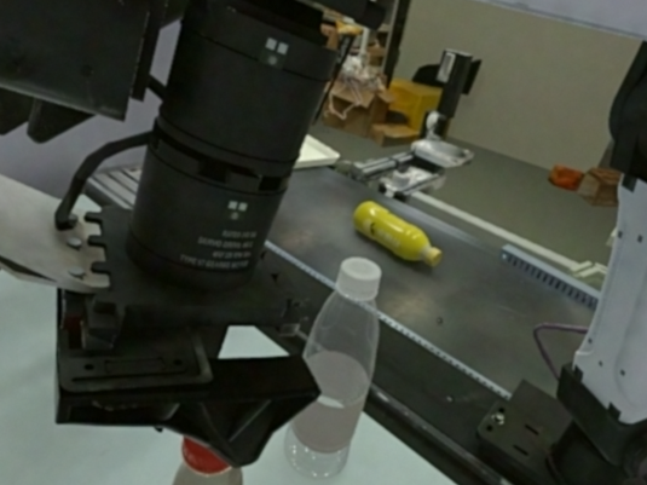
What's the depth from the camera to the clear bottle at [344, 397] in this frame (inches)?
15.2
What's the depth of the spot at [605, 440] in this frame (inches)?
14.8
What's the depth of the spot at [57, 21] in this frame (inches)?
5.2
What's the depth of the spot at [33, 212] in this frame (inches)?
7.4
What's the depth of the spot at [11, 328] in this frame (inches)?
21.8
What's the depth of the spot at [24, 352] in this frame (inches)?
20.7
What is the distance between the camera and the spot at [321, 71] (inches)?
6.5
